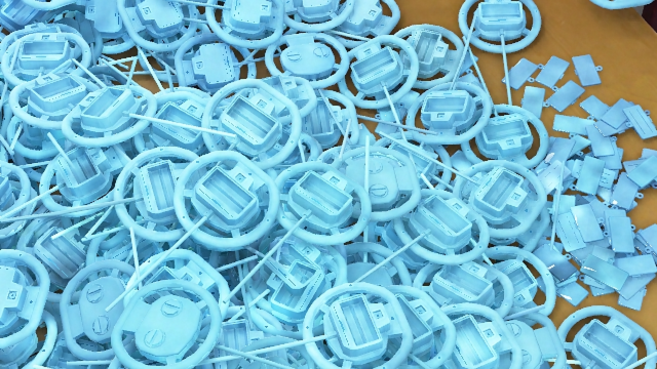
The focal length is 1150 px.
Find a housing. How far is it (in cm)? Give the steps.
Pixel: (260, 111)
Opposite edges: (213, 94), (294, 148)
Size in pixels = √((294 − 213)² + (148 − 94)²) = 97 px
Physical size ≈ 10.5 cm
Distance from the camera = focal length × physical size / size in pixels = 1150 × 10.5 / 97 = 124.5 cm
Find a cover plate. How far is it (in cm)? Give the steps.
Pixel: (606, 147)
Opposite edges: (590, 140), (616, 140)
Size in pixels = 616 − 590 = 26 px
Physical size ≈ 3.1 cm
Distance from the camera = focal length × physical size / size in pixels = 1150 × 3.1 / 26 = 137.1 cm
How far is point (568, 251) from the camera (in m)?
1.279
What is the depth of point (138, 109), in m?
1.234
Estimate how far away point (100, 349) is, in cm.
116.0
